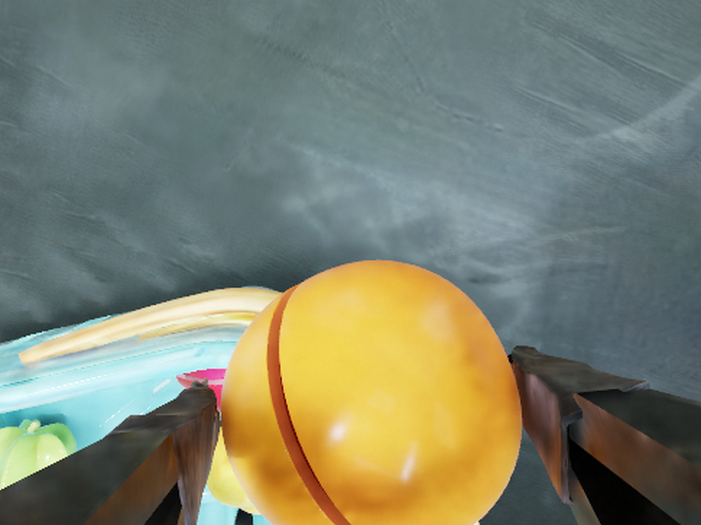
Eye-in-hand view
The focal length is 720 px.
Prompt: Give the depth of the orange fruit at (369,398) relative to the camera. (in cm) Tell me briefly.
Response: Depth: 11.6 cm.

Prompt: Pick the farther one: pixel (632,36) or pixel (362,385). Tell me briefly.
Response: Probably pixel (632,36).

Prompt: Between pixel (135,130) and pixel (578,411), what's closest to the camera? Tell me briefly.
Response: Pixel (578,411) is the nearer one.

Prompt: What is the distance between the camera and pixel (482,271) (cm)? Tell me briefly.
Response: Close to 32.8 cm.

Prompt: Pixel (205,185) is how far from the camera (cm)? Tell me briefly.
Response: About 31.5 cm from the camera.

